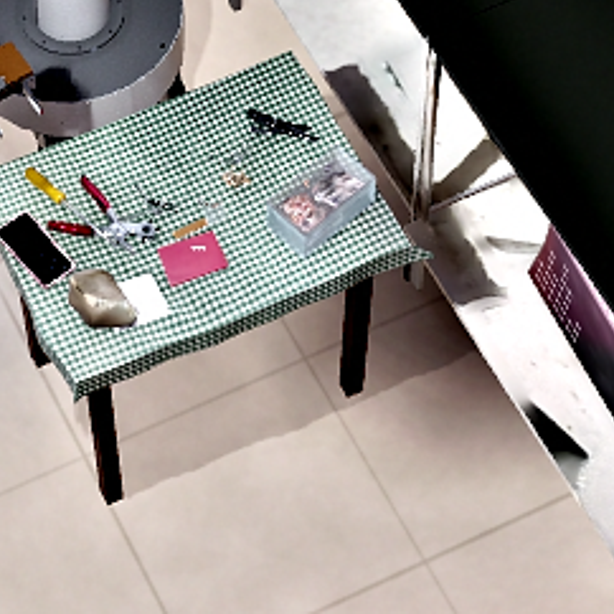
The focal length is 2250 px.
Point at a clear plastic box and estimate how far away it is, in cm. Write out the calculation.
Pixel: (320, 189)
Edge pixels: (278, 235), (362, 165)
Size in the image = sqrt((362 - 278)**2 + (235 - 165)**2) = 109 px
Physical size ~ 21.9 cm
Depth = focal length * physical size / size in the image = 2250 * 21.9 / 109 = 452.1 cm
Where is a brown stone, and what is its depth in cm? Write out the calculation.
Pixel: (92, 303)
Edge pixels: (76, 271), (119, 327)
Size in the image = sqrt((119 - 76)**2 + (327 - 271)**2) = 71 px
Physical size ~ 13.7 cm
Depth = focal length * physical size / size in the image = 2250 * 13.7 / 71 = 434.2 cm
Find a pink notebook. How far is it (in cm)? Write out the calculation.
Pixel: (209, 262)
Edge pixels: (162, 268), (220, 249)
Size in the image = sqrt((220 - 162)**2 + (268 - 249)**2) = 61 px
Physical size ~ 12.3 cm
Depth = focal length * physical size / size in the image = 2250 * 12.3 / 61 = 453.7 cm
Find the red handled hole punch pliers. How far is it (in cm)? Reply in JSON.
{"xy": [117, 232], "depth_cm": 454.1}
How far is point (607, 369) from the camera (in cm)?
464.7
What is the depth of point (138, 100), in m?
5.282
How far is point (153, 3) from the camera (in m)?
5.334
